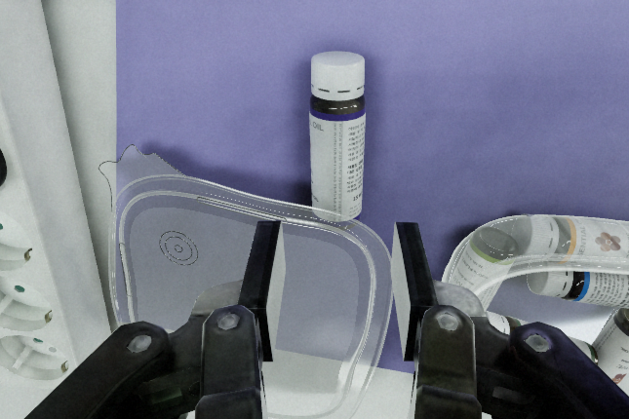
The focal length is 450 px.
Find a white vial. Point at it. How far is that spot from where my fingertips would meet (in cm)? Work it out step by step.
Where the fingertips would meet: pixel (338, 242), depth ≈ 14.8 cm
White vial: pixel (338, 182), depth ≈ 19.7 cm
Ahead = object depth - fingertip depth = 19.7 - 14.8 = 4.9 cm
Right of the fingertips ≈ 0.0 cm
Down from the fingertips ≈ -2.3 cm
Straight-line distance = sqrt(ahead^2 + right^2 + down^2) = sqrt(4.9^2 + 0.0^2 + (-2.3)^2) = 5.4 cm
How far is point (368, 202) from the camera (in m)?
0.23
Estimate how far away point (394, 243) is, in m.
0.14
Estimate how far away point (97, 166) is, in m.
0.22
